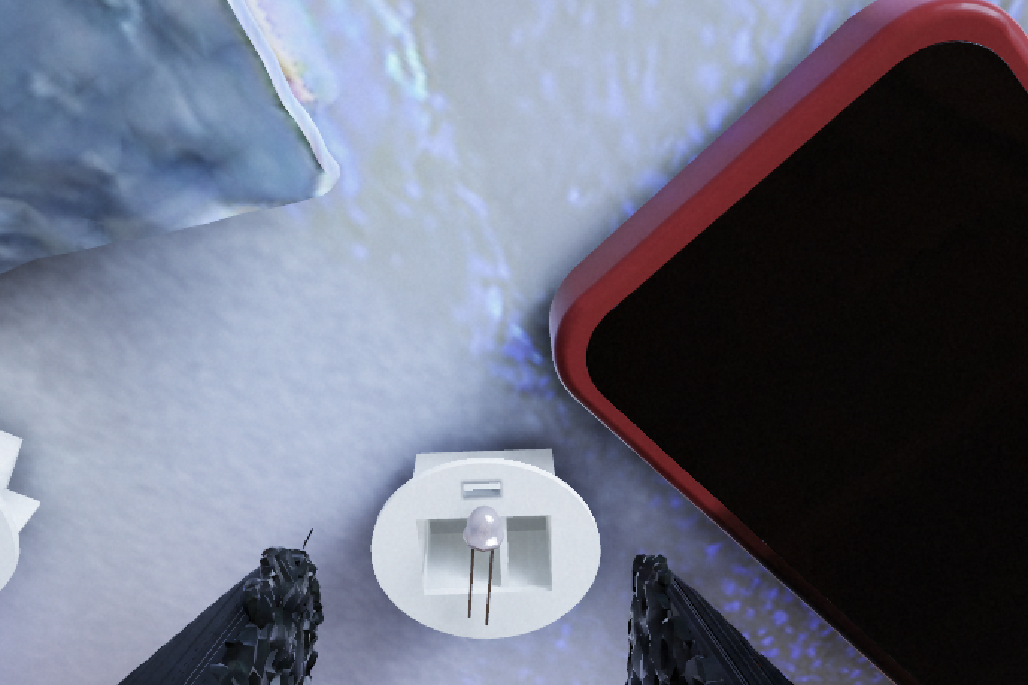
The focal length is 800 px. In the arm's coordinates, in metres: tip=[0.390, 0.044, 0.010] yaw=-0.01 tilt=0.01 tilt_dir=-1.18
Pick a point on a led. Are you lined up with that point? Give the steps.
Led: at (485, 533)
Going straight down, the gripper lands at: (472, 548)
Error right in the picture ≈ 0.002 m
Error up in the picture ≈ 0.003 m
Picture right, in the arm's axes = (cos(yaw), sin(yaw)) = (cos(-0.01), sin(-0.01)) = (1.000, -0.010)
Picture up, in the arm's axes = (-sin(yaw), cos(yaw)) = (0.010, 1.000)
Move = error right × picture right + error up × picture up = 0.002 × (1.000, -0.010) + 0.003 × (0.010, 1.000) = (0.002, 0.003) m
New position = tip + move = (0.390, 0.044) + (0.002, 0.003) = (0.392, 0.047) m
Distance to move = √(0.002² + 0.003²) = 0.004 m
Lined up (within 0.02 m)? 0.004 < 0.02, so yes
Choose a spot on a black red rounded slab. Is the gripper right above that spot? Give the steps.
Black red rounded slab: at (945, 206)
Going straight down, the gripper lands at: (472, 548)
Error right in the picture ≈ 0.052 m
Error up in the picture ≈ 0.048 m
Picture right, in the arm's axes = (cos(yaw), sin(yaw)) = (cos(-0.01), sin(-0.01)) = (1.000, -0.010)
Picture up, in the arm's axes = (-sin(yaw), cos(yaw)) = (0.010, 1.000)
Move = error right × picture right + error up × picture up = 0.052 × (1.000, -0.010) + 0.048 × (0.010, 1.000) = (0.052, 0.047) m
New position = tip + move = (0.390, 0.044) + (0.052, 0.047) = (0.442, 0.091) m
Distance to move = √(0.052² + 0.047²) = 0.070 m
Lined up (within 0.02 m)? 0.070 ≥ 0.02, so no
